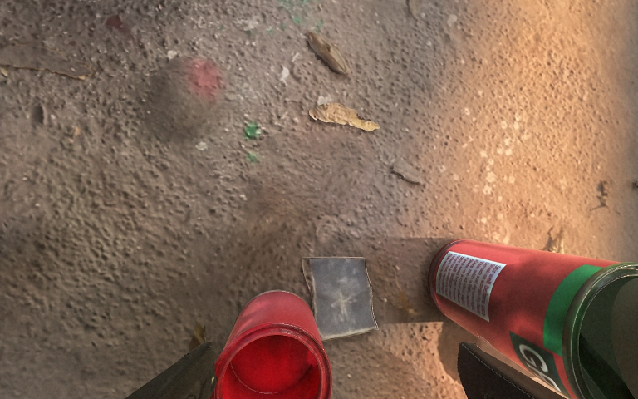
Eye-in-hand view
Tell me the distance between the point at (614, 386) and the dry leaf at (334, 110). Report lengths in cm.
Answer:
roughly 26.5 cm
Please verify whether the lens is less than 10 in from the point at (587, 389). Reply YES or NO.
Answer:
YES
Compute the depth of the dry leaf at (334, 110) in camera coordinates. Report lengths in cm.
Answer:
roughly 22.2 cm
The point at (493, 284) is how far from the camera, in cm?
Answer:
roughly 15.5 cm
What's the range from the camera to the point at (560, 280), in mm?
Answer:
roughly 124 mm
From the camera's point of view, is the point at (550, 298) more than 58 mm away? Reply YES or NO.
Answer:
YES
